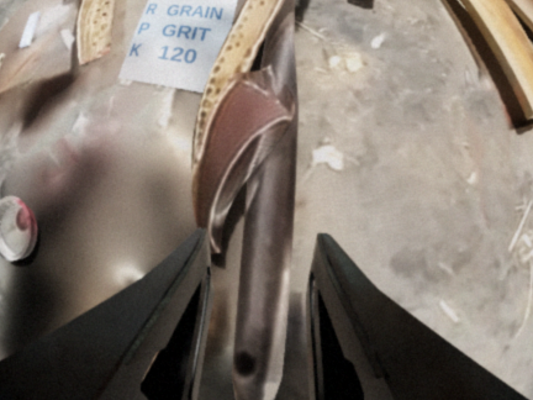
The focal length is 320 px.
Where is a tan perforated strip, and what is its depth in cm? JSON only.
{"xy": [253, 29], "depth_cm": 16.5}
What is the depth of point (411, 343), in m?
0.042
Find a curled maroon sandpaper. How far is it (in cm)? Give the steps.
Pixel: (235, 148)
Edge pixels: (194, 220), (269, 80)
Size in the image = √((269 - 194)² + (220 - 80)²) = 159 px
Actual size ≈ 8.0 cm
Distance = focal length × actual size / size in the image = 320 × 8.0 / 159 = 16.1 cm
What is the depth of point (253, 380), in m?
0.126
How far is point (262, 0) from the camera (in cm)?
16.4
